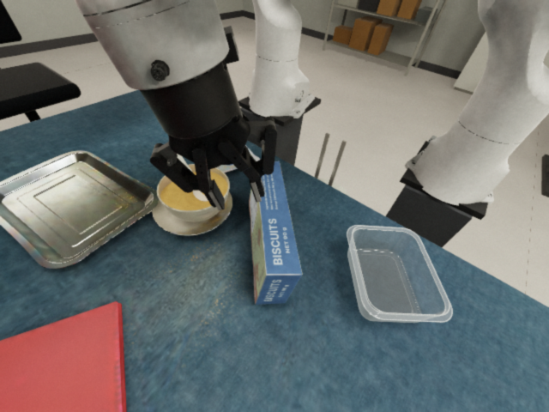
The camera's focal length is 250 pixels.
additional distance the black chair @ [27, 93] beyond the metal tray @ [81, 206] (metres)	0.723
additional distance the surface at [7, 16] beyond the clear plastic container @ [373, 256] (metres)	0.844
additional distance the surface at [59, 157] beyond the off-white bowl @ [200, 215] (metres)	0.107
